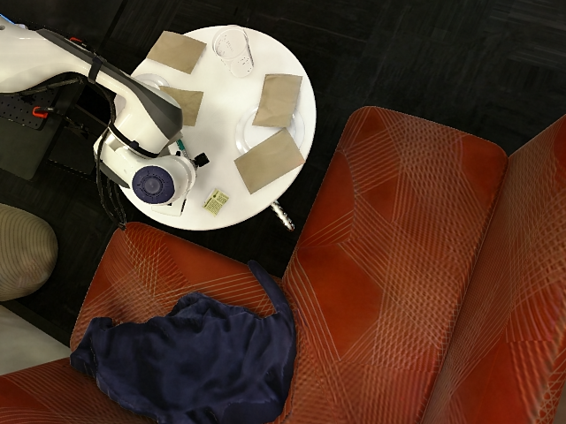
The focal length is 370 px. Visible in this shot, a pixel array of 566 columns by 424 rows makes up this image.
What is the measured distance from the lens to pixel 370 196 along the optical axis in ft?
3.84

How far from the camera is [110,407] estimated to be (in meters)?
1.09

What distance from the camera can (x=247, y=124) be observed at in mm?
981

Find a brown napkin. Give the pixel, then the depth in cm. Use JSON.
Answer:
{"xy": [254, 175], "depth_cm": 95.6}

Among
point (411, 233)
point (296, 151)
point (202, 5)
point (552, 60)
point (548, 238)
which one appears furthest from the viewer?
point (202, 5)

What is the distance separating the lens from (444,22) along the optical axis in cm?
171.1

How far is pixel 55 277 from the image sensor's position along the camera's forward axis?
5.969 feet

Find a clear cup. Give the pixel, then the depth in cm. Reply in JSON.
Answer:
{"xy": [233, 48], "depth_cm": 100.9}

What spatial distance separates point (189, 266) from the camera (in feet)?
4.08

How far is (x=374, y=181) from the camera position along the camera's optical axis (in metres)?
1.18

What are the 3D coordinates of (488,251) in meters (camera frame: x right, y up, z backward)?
(0.572, -0.110, -1.028)

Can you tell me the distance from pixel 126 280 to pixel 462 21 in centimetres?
181.4

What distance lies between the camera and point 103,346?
1191 mm

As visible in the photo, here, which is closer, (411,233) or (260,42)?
(260,42)

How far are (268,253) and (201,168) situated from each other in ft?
2.42

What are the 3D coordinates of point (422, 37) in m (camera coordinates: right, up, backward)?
(0.647, 0.812, -1.716)

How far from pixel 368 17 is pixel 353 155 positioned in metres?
0.97

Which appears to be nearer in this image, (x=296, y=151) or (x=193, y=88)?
(x=296, y=151)

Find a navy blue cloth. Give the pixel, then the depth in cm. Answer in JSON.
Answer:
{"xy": [238, 361], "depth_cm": 109.3}

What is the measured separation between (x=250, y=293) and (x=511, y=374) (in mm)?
719
